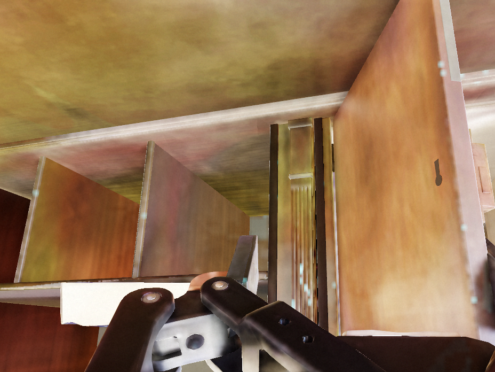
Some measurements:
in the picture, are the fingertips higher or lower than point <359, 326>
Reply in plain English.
The fingertips are higher in the picture.
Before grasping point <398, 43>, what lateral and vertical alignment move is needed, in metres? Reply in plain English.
Adjust 0.028 m right and 0.084 m up.
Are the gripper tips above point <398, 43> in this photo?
No.
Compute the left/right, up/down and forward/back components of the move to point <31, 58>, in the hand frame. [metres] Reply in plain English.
Roughly 0.200 m left, 0.077 m up and 0.124 m forward.
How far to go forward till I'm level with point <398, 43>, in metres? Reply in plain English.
0.068 m more.
